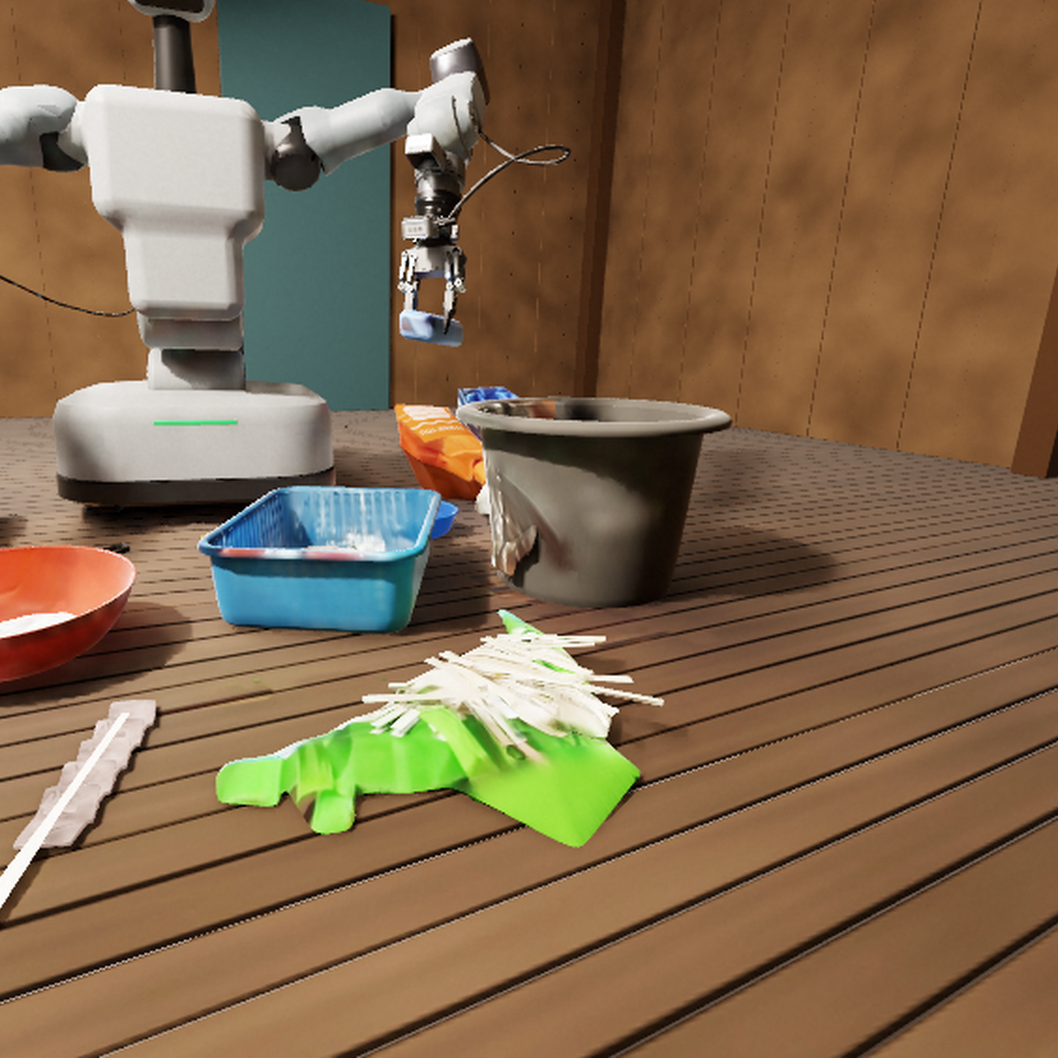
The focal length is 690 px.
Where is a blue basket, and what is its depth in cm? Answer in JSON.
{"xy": [323, 589], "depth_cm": 91.3}
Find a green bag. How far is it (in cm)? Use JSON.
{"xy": [567, 785], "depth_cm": 60.7}
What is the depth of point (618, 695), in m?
0.714
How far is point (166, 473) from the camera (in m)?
1.400
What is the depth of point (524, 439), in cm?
99.8
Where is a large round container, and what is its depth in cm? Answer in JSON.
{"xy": [565, 526], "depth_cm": 101.1}
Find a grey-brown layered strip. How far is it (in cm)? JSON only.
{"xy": [87, 783], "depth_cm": 60.8}
